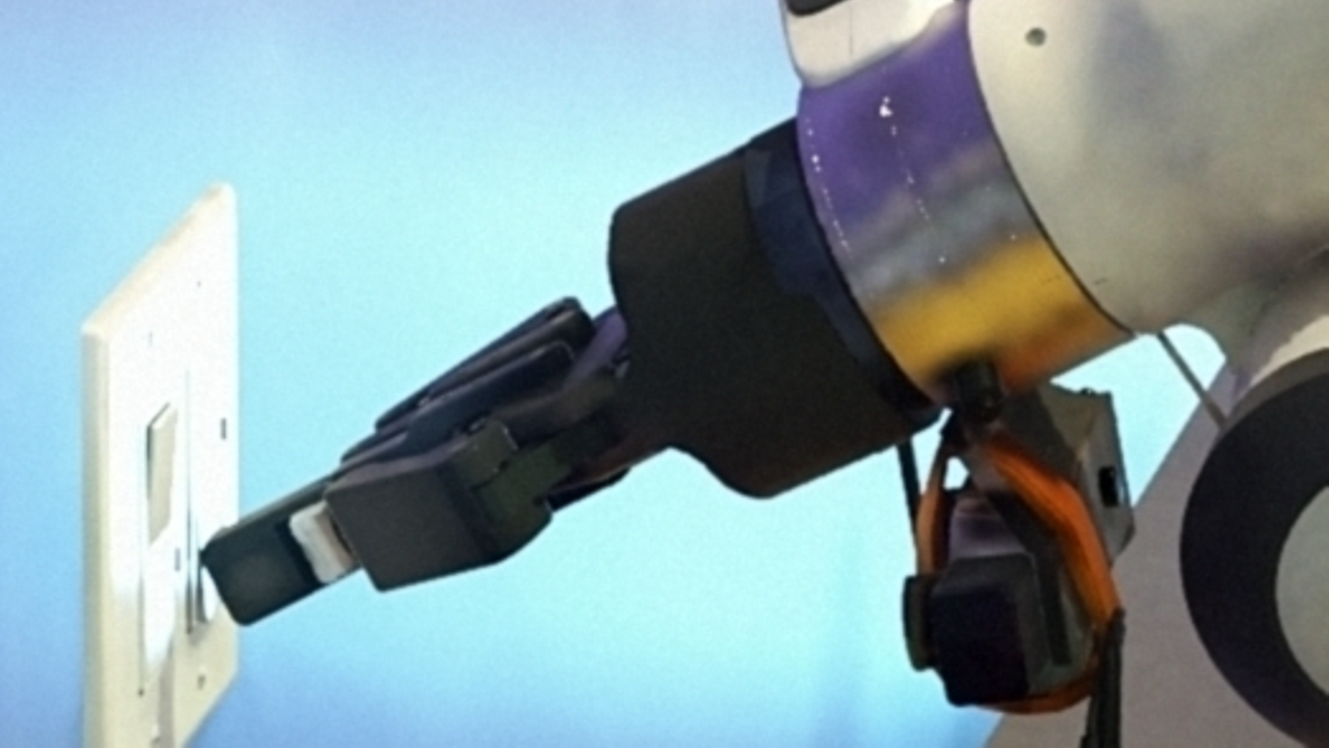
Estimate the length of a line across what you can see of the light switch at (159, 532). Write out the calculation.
Actual size ≈ 6.3 cm
Opposite edges: (154, 674), (165, 411)
Size in the image = √((165 − 154)² + (674 − 411)²) = 263 px
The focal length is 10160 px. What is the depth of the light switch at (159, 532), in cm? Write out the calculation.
Distance = focal length × actual size / size in the image = 10160 × 6.3 / 263 = 243.4 cm
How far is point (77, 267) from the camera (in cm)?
230.6
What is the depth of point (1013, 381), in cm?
229.2
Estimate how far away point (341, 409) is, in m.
2.573
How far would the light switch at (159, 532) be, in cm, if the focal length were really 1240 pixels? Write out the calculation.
Distance = focal length × actual size / size in the image = 1240 × 6.3 / 263 = 29.7 cm
